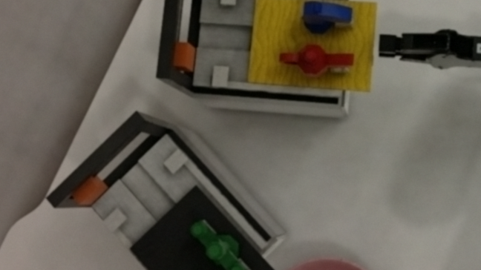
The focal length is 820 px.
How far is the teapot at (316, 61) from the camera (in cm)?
83.3
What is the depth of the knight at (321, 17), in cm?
83.6
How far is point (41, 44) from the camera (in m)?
0.933
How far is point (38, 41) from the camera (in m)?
0.923
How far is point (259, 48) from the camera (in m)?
0.877
